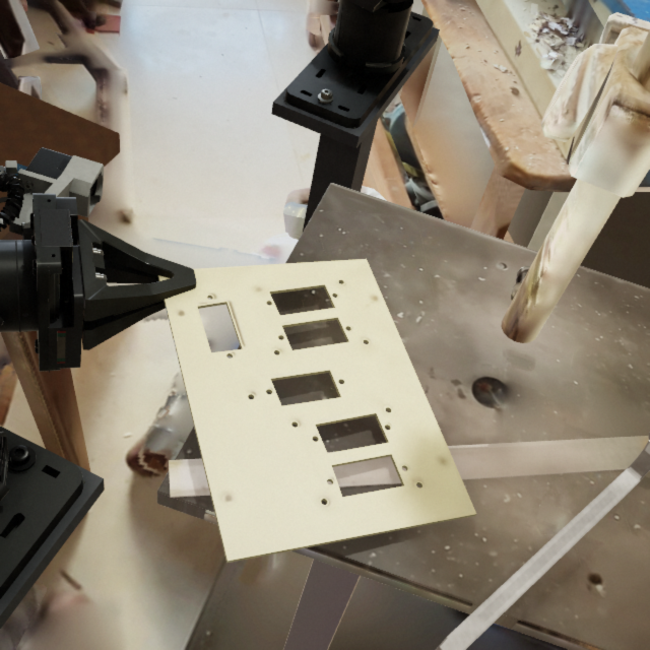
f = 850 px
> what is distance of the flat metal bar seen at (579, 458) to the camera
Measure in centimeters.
54
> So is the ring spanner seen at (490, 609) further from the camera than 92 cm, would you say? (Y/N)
N.
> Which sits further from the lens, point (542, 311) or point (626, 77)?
point (542, 311)
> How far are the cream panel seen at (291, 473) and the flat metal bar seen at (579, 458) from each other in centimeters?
19
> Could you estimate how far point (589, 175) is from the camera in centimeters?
39
